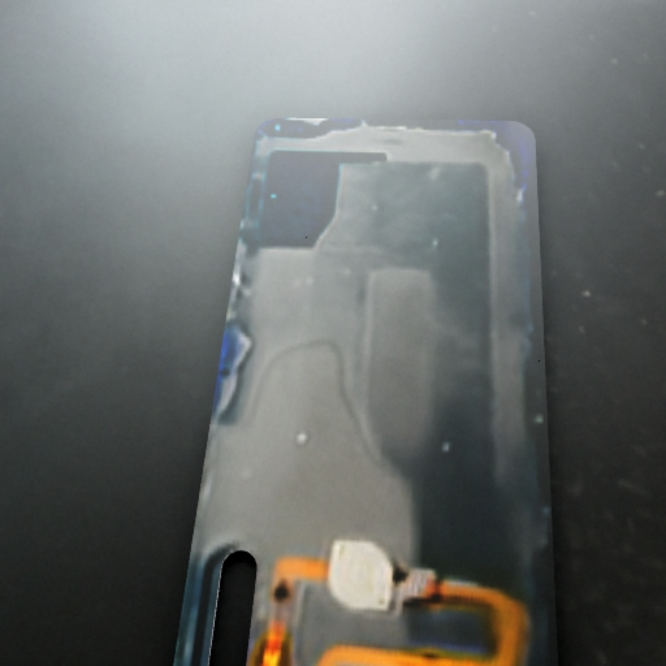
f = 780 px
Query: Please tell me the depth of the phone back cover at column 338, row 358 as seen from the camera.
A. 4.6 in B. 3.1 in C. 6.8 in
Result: C
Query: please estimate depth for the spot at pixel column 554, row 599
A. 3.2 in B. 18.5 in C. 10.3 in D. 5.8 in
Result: D
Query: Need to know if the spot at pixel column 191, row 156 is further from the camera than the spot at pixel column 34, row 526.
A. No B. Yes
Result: B
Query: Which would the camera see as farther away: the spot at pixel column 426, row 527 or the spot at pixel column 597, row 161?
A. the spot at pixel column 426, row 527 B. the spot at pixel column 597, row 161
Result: B
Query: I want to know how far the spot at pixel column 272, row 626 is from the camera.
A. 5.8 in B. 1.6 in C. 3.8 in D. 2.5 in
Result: A
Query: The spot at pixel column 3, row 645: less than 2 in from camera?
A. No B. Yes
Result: A
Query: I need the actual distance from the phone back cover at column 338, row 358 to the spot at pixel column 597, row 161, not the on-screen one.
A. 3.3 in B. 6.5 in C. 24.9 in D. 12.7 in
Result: A
